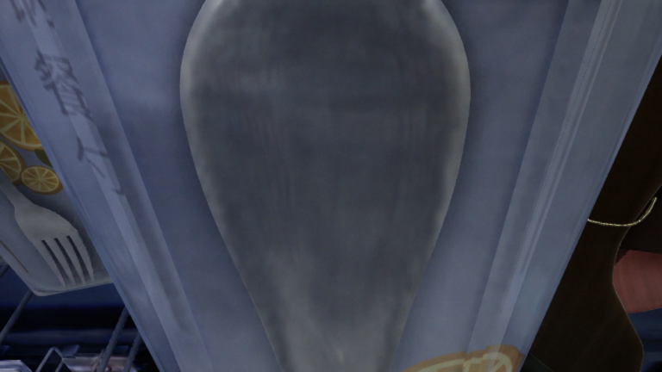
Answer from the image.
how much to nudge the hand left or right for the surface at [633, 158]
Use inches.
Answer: 3.1 in to the right.
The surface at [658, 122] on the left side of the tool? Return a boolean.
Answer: False
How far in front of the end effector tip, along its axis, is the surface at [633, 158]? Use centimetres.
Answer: 3.8 cm.
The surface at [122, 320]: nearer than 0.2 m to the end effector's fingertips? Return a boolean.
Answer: False
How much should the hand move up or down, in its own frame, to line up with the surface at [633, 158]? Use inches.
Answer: 1.3 in up.
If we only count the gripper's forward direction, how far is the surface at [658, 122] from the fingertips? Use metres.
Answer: 0.034 m.
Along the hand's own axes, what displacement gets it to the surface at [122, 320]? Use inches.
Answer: 6.6 in to the left, 6.0 in down, 6.8 in forward.
